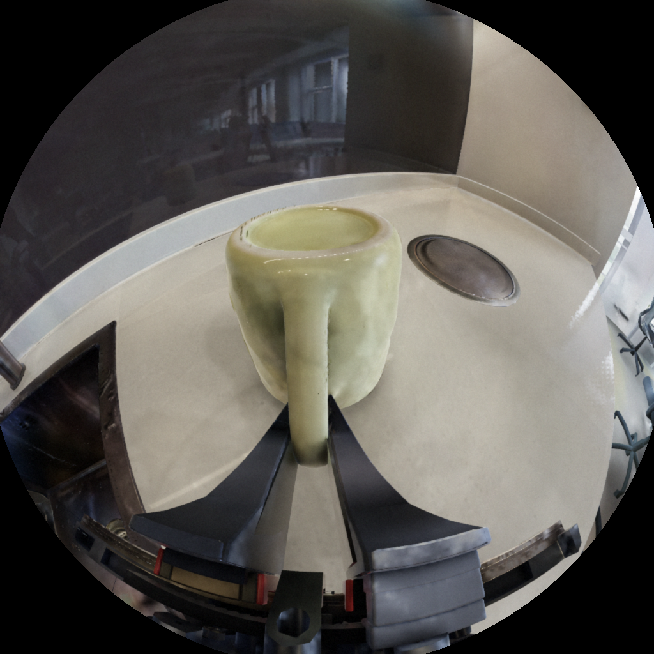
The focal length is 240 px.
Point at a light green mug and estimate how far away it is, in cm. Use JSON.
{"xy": [334, 334], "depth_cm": 8.8}
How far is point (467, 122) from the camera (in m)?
0.505
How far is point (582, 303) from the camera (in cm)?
23.5
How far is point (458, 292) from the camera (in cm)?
22.9
